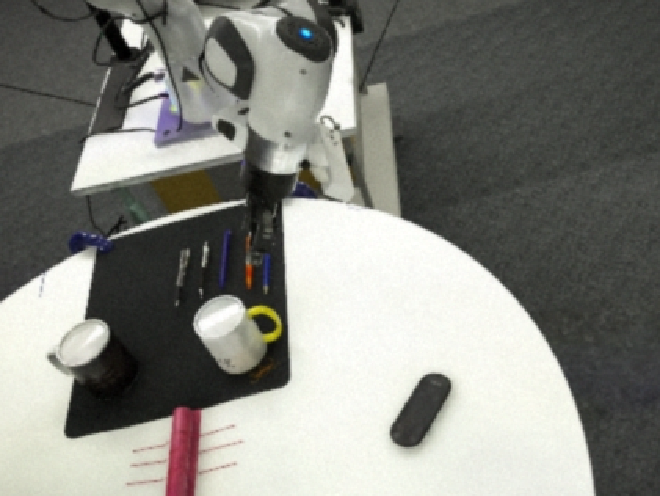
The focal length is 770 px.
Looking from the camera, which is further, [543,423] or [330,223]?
[330,223]

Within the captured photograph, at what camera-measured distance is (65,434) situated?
122.6 centimetres

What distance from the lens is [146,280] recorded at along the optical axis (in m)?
1.408

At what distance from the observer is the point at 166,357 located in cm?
127.1

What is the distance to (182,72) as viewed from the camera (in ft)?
5.035

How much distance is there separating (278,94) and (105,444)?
0.625 metres

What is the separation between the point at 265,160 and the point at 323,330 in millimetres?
352

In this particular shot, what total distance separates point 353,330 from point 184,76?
26.03 inches

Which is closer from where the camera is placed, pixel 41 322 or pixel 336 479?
pixel 336 479

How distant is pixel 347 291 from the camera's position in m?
1.255

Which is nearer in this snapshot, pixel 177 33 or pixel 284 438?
pixel 284 438

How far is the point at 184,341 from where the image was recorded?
128.3 cm

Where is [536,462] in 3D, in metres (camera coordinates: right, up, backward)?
(0.266, -0.276, -0.969)

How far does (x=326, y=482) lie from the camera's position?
3.409ft

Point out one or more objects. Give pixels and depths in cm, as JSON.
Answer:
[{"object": "white cup", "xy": [226, 330], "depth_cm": 114.4}]

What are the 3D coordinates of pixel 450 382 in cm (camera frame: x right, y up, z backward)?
(17.1, -19.0, -107.4)

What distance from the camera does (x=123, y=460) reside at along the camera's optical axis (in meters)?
1.163

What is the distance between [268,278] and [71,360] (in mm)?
337
